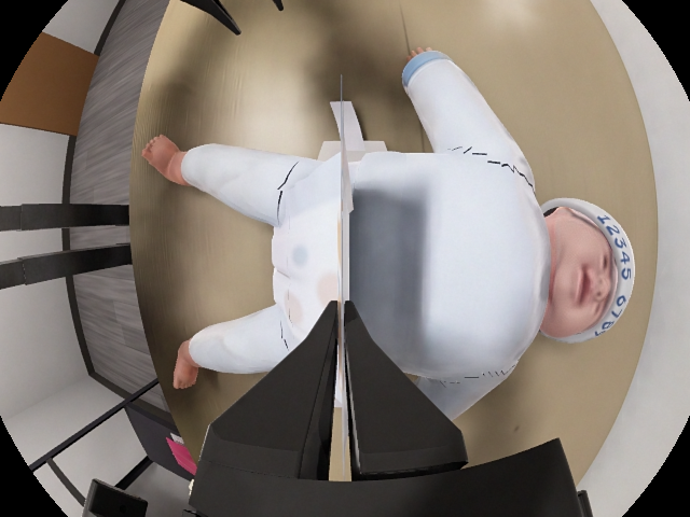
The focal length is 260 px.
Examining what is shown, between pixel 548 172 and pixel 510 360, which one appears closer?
pixel 510 360

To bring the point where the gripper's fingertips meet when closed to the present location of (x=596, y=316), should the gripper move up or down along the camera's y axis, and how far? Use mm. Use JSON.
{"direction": "down", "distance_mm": 20}

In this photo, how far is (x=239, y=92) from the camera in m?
0.253

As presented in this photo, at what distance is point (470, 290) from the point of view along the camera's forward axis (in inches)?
5.54

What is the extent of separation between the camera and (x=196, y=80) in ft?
0.851

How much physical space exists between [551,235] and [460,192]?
8.1 centimetres

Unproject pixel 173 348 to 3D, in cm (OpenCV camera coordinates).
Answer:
(-25.4, 13.3, 31.2)

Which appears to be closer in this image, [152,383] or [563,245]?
[563,245]

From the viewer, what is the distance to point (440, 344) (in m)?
0.151

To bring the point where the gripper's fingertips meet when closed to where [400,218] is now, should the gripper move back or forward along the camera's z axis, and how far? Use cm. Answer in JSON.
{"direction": "forward", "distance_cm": 4.1}

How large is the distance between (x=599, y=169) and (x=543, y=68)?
0.471ft

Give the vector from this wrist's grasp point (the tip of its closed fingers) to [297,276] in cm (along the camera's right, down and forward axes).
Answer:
(-2.9, -1.1, 5.5)

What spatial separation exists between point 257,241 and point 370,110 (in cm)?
18.3

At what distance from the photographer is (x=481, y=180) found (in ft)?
0.474

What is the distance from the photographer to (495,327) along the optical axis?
0.462ft

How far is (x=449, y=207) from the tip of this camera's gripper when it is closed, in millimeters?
87

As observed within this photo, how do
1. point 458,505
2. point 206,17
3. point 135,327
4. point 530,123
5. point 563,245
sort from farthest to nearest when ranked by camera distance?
point 135,327, point 206,17, point 530,123, point 563,245, point 458,505

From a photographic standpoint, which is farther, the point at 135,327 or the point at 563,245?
the point at 135,327

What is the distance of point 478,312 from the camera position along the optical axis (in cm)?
14.1

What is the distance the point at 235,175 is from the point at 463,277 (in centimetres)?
18.0

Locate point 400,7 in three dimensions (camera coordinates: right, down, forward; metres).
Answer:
(0.069, -0.312, 0.211)

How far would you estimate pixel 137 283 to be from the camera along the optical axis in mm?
310

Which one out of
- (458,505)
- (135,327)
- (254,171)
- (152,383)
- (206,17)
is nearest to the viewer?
(458,505)

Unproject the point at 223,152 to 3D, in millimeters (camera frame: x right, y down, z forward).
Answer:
(-107, -94, 201)

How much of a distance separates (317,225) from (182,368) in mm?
267

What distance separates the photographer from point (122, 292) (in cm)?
123.9

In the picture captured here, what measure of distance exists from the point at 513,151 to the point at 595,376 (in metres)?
0.357
